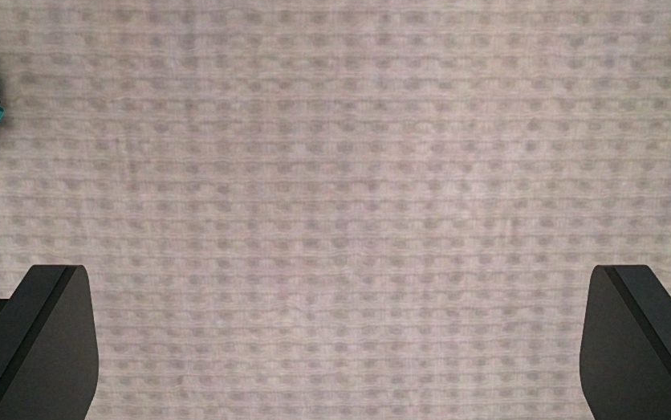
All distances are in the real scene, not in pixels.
- range the spot at (274,183) to the spot at (386,156): 4 cm
- measured distance the spot at (175,136) to the spot at (322,400): 13 cm
- lens-to-spot at (311,165) distance: 33 cm
